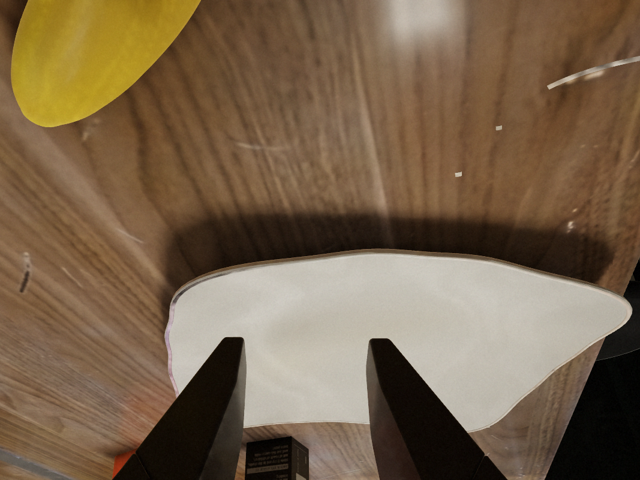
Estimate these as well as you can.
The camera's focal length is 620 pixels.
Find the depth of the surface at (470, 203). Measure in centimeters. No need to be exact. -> 25 centimeters.
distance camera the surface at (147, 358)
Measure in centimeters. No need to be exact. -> 36 centimeters.
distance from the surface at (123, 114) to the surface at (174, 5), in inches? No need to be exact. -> 3 inches.
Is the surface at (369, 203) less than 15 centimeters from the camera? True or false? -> False.
